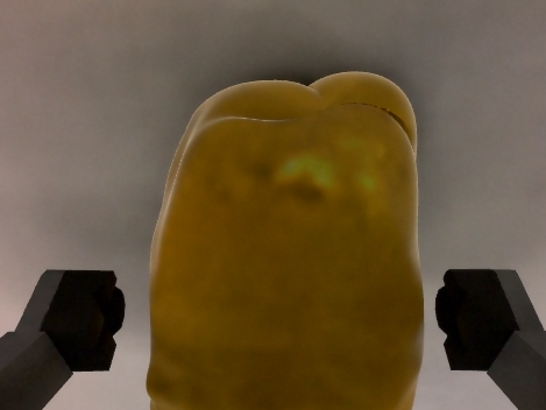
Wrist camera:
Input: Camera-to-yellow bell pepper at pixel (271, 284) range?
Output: About 8.6 centimeters.
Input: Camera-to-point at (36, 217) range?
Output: About 15.3 centimeters.
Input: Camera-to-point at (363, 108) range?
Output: About 8.9 centimeters.
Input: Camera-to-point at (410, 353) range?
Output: About 9.9 centimeters.
